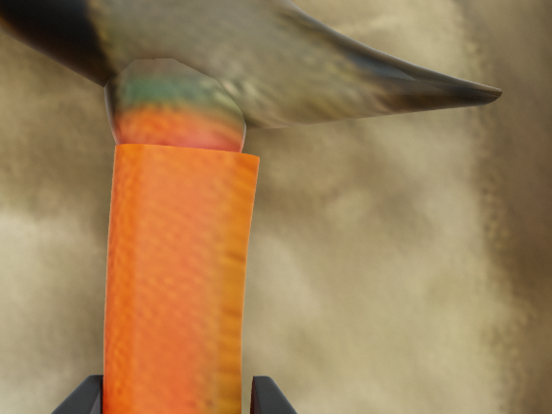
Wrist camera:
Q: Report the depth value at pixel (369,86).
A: Around 4.3 inches
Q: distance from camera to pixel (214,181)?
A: Around 3.9 inches
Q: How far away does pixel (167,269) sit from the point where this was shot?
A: Around 3.9 inches
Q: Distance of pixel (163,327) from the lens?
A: Around 3.8 inches
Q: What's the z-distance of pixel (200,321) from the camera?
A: Around 3.9 inches
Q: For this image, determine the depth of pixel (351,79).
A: Around 4.3 inches
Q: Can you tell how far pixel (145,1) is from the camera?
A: Around 3.8 inches
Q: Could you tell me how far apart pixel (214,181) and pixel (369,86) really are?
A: Around 1.2 inches
